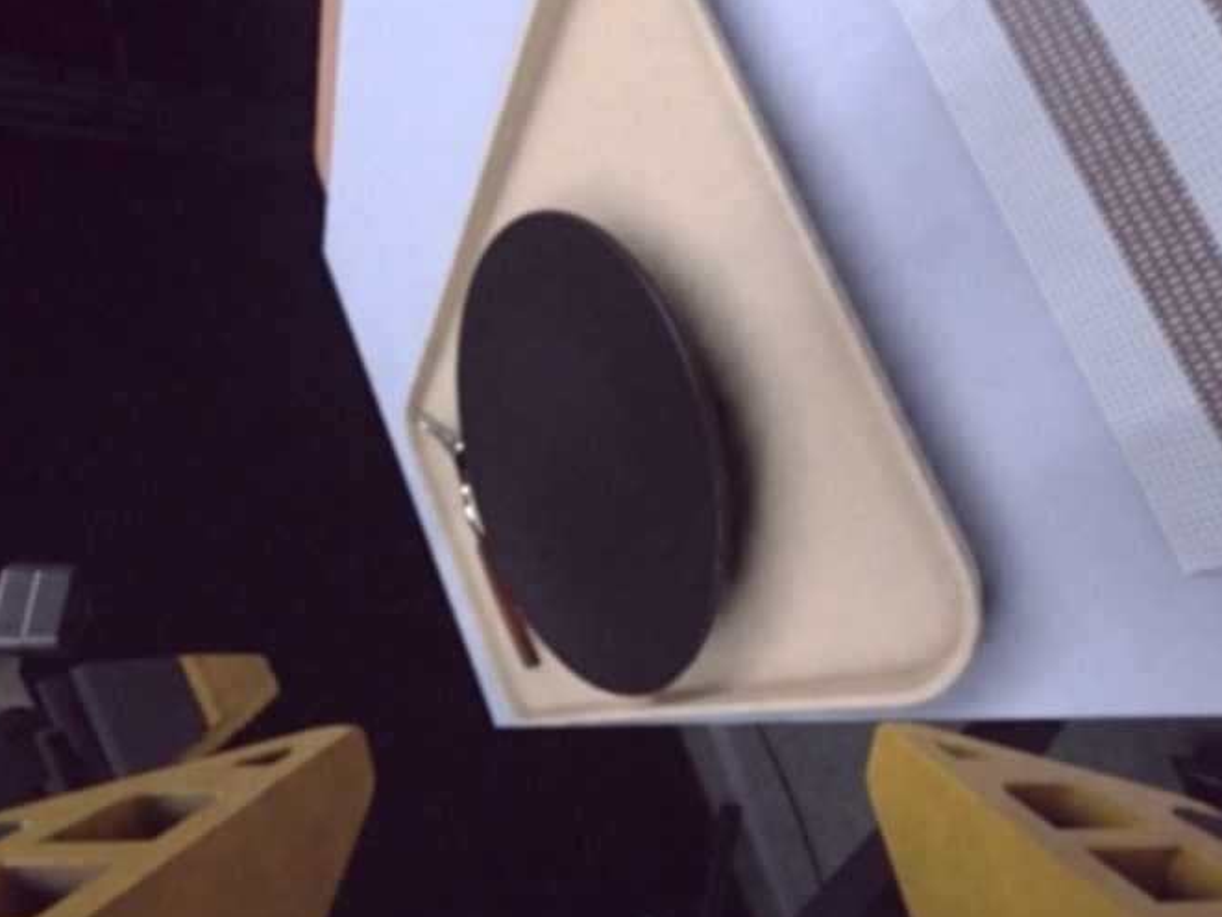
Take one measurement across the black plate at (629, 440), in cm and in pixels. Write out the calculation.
Actual span ≈ 19.7 cm
Opposite edges: (538, 209), (646, 696)
Apparent span = √((646 - 538)² + (696 - 209)²) = 499 px
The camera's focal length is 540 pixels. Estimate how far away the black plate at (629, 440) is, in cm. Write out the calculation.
Depth = focal length · actual span / apparent span = 540 · 19.7 / 499 = 21.3 cm
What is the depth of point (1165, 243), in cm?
9.9
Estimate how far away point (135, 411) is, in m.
1.099
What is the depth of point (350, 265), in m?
0.499
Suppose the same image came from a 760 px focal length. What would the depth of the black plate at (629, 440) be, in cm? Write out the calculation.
Depth = focal length · actual span / apparent span = 760 · 19.7 / 499 = 30.0 cm
